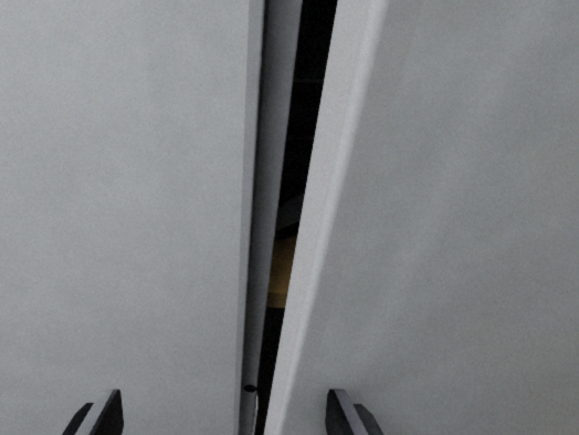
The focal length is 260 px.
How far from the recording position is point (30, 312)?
20.6cm

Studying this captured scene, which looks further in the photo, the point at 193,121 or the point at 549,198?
the point at 193,121

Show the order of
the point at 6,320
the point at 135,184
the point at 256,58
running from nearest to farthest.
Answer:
the point at 256,58 < the point at 135,184 < the point at 6,320

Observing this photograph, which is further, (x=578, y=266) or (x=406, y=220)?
(x=578, y=266)

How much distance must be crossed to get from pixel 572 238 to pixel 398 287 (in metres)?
0.051

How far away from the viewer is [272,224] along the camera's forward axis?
213mm

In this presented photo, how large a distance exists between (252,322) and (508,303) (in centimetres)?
21.5

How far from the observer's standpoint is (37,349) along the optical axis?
233mm

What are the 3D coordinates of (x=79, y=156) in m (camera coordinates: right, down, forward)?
(-0.142, -0.041, 0.147)

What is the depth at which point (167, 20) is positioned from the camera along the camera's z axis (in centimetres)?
12.5

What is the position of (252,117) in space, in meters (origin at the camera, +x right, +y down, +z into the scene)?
(-0.026, -0.059, 0.154)

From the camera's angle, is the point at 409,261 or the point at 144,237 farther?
the point at 144,237

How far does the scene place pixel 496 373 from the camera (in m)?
0.135

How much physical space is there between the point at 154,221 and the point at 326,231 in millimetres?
157

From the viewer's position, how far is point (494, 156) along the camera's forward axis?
70 millimetres

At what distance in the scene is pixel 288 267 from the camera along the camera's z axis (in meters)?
0.316

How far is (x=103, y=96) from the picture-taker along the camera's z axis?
0.440ft

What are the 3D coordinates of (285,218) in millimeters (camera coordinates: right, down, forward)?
(-14, 1, 340)

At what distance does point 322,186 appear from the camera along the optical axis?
0.067 metres

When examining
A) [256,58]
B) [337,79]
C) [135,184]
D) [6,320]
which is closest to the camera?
[337,79]

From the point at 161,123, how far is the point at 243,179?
0.062 m

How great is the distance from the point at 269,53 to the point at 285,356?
0.160 metres

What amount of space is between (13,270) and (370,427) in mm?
286
